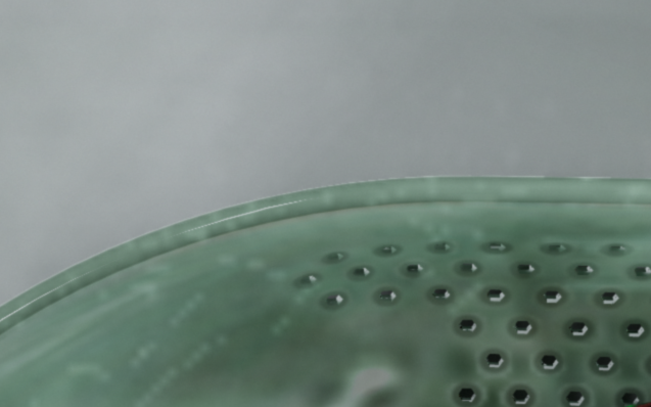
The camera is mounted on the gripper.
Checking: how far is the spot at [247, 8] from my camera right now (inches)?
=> Roughly 8.5 inches.
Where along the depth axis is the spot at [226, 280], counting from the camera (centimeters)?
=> Close to 17.8 centimeters.
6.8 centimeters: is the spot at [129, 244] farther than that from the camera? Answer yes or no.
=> yes
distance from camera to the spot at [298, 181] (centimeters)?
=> About 21.8 centimeters from the camera.
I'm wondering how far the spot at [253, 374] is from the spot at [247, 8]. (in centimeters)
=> I'd say 6.4 centimeters.
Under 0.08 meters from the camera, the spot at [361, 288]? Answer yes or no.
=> no
